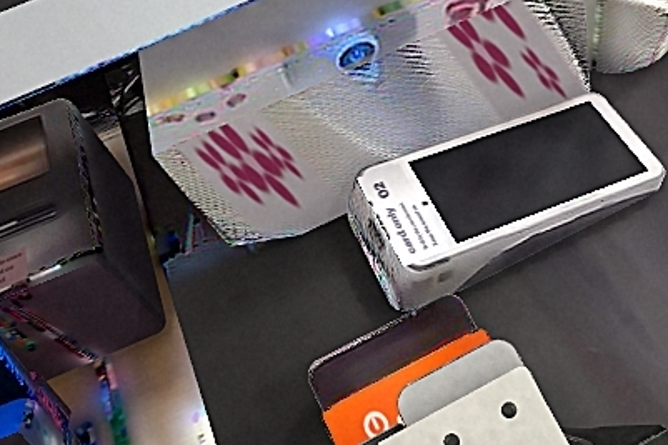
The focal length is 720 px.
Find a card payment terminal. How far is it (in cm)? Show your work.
Pixel: (593, 170)
Opposite edges: (363, 248), (637, 137)
Span in pixels = √((637 - 363)² + (248 - 137)²) = 296 px
Physical span ≈ 17.5 cm
Depth = focal length · physical span / span in pixels = 720 · 17.5 / 296 = 42.6 cm
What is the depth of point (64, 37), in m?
0.255
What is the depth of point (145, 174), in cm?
48.5
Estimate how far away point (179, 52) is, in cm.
32.2
